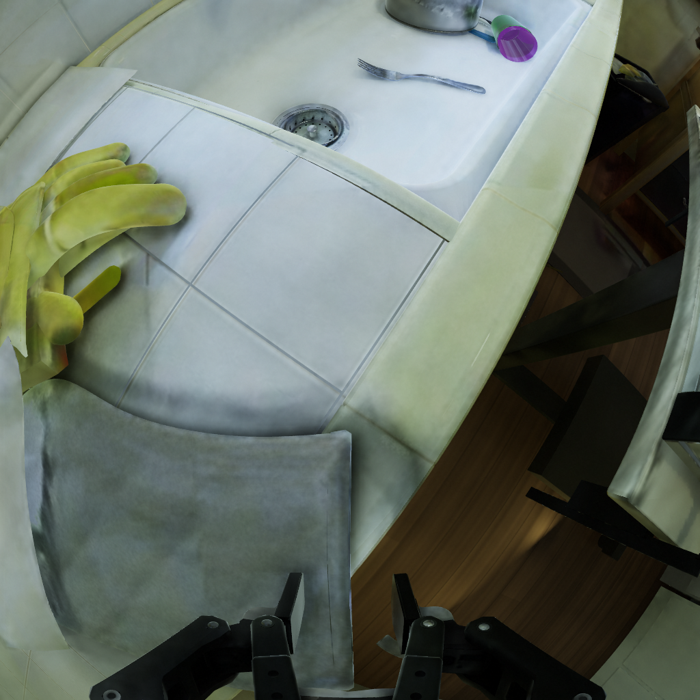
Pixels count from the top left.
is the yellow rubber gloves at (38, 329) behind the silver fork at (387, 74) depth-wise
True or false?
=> false
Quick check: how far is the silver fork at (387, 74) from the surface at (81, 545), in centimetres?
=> 66.5cm
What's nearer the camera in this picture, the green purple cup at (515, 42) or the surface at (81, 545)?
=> the surface at (81, 545)
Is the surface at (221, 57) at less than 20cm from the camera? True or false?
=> false
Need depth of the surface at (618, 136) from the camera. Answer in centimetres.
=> 85.6cm
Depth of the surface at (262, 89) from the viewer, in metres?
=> 0.409m
